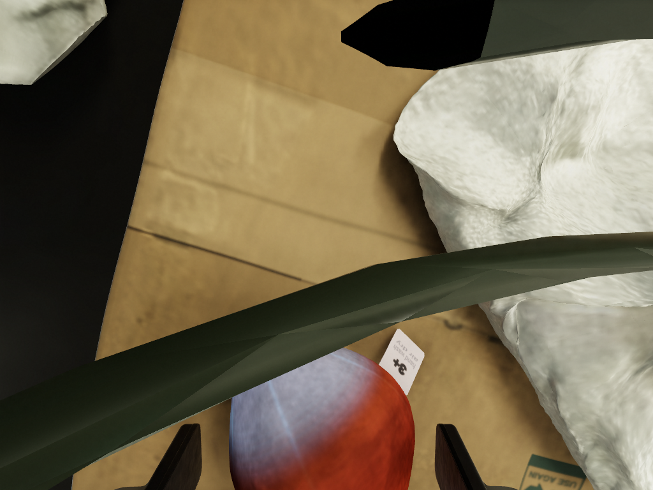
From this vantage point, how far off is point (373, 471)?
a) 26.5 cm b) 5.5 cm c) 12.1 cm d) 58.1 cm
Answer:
c
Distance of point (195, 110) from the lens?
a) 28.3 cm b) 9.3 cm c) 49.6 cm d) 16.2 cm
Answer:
d
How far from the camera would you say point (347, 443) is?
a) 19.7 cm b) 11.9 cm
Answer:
b
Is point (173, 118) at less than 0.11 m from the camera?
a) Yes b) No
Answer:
b
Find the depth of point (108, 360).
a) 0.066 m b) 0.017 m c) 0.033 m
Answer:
b
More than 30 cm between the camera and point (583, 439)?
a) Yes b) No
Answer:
b
